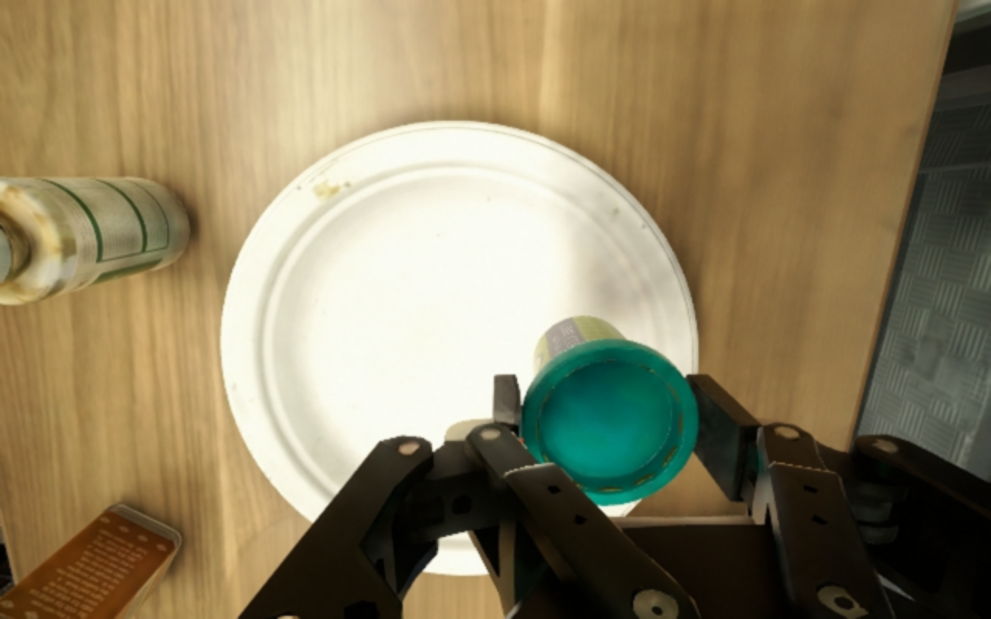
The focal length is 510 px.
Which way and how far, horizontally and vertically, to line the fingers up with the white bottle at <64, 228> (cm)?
17.5 centimetres left, then 5.3 centimetres up.
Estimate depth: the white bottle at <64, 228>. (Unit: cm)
16.8 centimetres.
